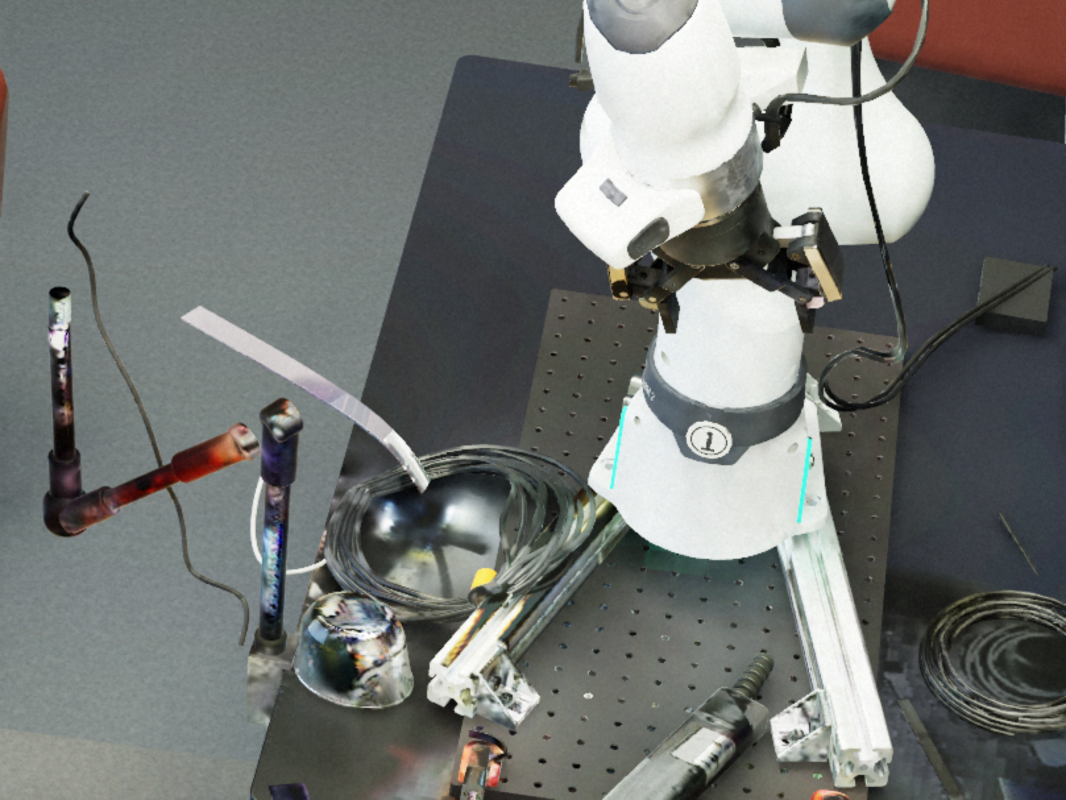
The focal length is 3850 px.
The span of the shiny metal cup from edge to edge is 8 centimetres.
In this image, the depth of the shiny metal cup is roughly 286 centimetres.
